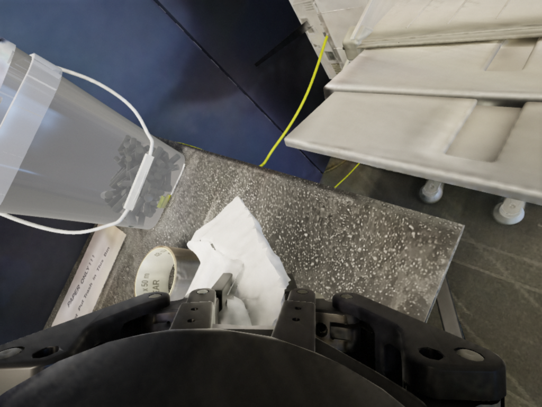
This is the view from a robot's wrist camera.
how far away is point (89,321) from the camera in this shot About 0.084 m.
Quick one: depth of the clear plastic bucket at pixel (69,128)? Estimated at 0.308 m.
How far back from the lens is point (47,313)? 0.562 m.
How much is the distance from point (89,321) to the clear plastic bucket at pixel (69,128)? About 0.317 m, straight-line.
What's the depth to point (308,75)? Estimated at 0.983 m.
